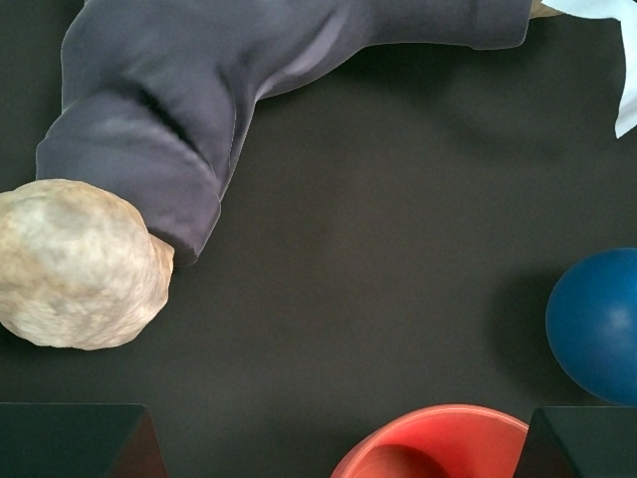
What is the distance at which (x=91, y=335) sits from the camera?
0.177 meters

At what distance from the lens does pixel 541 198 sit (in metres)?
0.272

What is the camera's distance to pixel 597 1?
0.671 feet

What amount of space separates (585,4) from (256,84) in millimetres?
128

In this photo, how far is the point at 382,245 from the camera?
10.04 inches

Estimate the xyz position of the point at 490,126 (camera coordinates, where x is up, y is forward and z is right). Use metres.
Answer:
(0.057, 0.283, 0.088)

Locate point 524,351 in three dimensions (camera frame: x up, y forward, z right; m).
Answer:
(-0.050, 0.245, 0.091)

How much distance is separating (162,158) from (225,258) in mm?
68

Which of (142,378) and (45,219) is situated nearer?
(45,219)

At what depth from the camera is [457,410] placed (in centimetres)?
14.9

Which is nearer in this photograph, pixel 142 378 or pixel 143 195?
pixel 143 195

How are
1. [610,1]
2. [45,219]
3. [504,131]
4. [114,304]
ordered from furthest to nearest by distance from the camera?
[504,131] > [610,1] > [114,304] > [45,219]

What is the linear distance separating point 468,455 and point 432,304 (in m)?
0.072

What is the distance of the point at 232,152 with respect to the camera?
0.223 metres

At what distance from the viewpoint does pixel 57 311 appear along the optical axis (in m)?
0.160

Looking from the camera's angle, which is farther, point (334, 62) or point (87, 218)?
point (334, 62)

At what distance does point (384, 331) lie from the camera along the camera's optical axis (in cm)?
24.2

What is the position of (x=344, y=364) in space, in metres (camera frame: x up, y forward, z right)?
(-0.054, 0.235, 0.011)

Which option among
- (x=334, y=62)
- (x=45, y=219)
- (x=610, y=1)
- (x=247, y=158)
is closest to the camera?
(x=45, y=219)

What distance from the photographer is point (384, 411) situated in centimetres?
23.1

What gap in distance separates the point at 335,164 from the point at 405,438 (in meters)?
0.128

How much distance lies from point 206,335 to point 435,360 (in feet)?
0.325

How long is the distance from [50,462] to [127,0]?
18.7 centimetres
